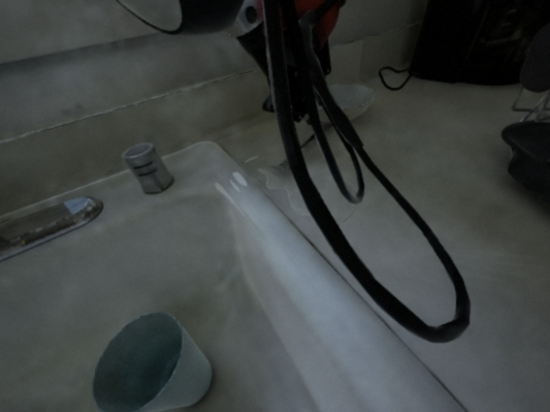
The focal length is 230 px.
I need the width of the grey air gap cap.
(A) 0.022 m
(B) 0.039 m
(B)
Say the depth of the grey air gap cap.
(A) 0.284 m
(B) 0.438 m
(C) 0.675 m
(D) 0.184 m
(A)
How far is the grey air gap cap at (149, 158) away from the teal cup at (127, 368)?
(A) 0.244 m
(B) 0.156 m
(A)
